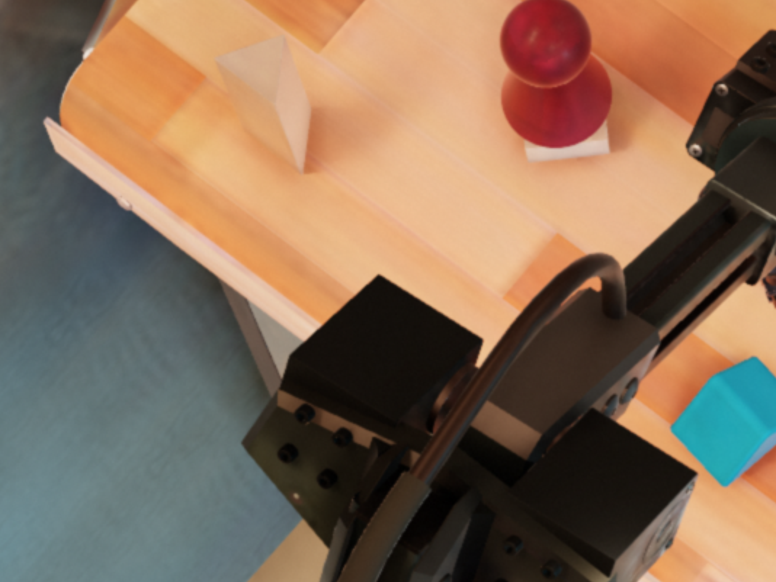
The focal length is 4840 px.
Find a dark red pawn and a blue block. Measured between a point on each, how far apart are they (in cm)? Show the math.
Dark red pawn: pixel (552, 112), depth ≈ 166.0 cm
Blue block: pixel (743, 431), depth ≈ 164.5 cm
Offset across the image ≈ 12.7 cm
Depth offset = 166.0 − 164.5 = 1.5 cm
Distance = √(offset across the image² + depth offset²) = √(12.7² + 1.5²) = 12.8 cm
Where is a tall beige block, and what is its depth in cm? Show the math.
Pixel: (282, 124)
Edges: (240, 123), (308, 97)
Size in the image = √((308 − 240)² + (123 − 97)²) = 73 px
Actual size ≈ 2.5 cm
Distance from the camera = focal length × actual size / size in the image = 4840 × 2.5 / 73 = 165.8 cm
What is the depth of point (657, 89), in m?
1.701
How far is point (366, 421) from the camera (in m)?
1.244
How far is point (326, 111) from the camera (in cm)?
169.9
